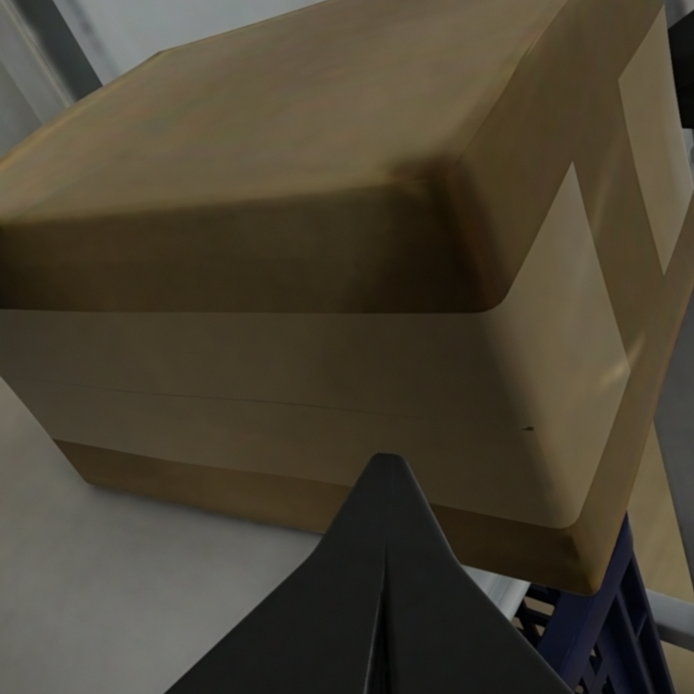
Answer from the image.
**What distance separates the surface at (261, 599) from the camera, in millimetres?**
approx. 159 millimetres

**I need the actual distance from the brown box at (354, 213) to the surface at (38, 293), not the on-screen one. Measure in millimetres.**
approx. 85 millimetres

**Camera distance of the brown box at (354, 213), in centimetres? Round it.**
approx. 9 centimetres

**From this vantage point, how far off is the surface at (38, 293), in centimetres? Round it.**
approx. 15 centimetres

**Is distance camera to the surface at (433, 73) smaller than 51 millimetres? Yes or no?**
no

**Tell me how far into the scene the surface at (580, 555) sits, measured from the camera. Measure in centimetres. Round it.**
approx. 12 centimetres

